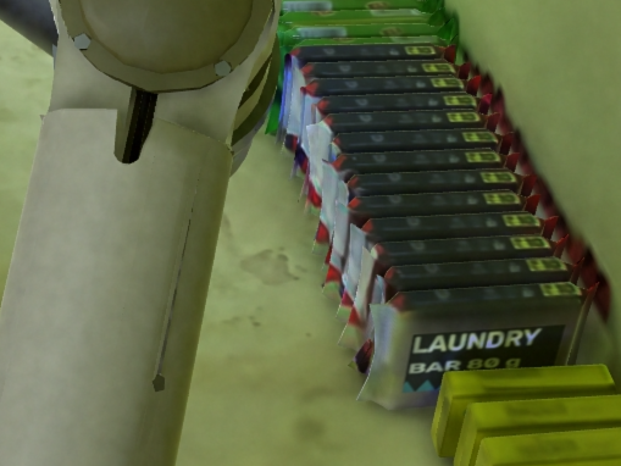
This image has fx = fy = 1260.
distance from the spot at pixel (258, 5) to the green soap pack seen at (343, 6)? (Unit: cm) Round it. Reply in plain English.
I'd say 43 centimeters.
Between the spot at pixel (51, 386) and the spot at pixel (147, 49), how far is it? (Unit: cm) Round it. Reply in plain English.
About 7 centimeters, straight-line.
Does the green soap pack seen at (343, 6) appear closer to the camera than the spot at pixel (258, 5) in this picture?
no
Say how far the spot at pixel (93, 81) is from the spot at pixel (343, 259). (Unit: cm) Round it. Reply in plain English.
~31 centimeters
Depth reading at the spot at pixel (51, 386)? (Unit: cm) Round it. Reply in plain English.
I'd say 24 centimeters.
What distance is the spot at pixel (183, 359) from the camera at? (Unit: cm) Round it. Reply in plain English.
Roughly 26 centimeters.
Please tell me the depth of the spot at pixel (93, 81) as seen from the camera. (Unit: cm) Round it. Reply in plain English.
The camera is 27 centimeters from the spot at pixel (93, 81).
What's the depth to the spot at pixel (92, 81)? (Unit: cm) Round it. Reply in plain English.
27 centimeters, roughly.
